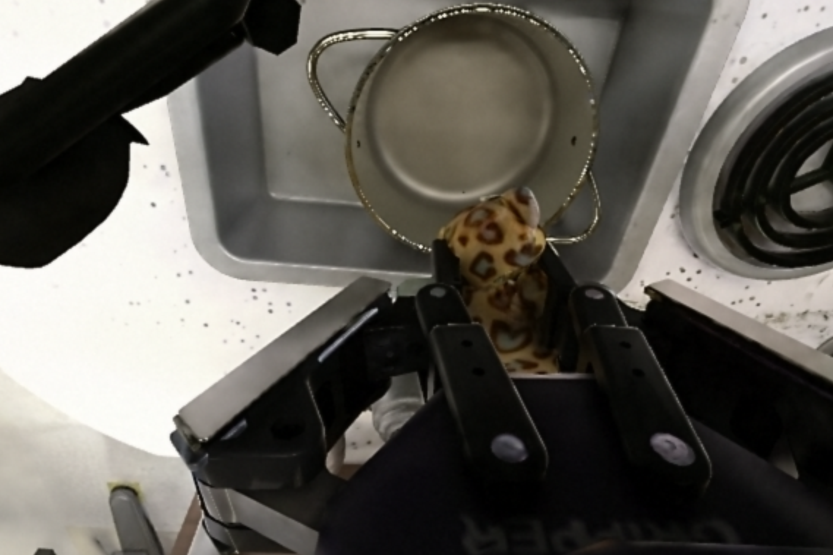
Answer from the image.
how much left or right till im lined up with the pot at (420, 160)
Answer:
Left: 2 cm.
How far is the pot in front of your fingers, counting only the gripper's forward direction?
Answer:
15 cm.
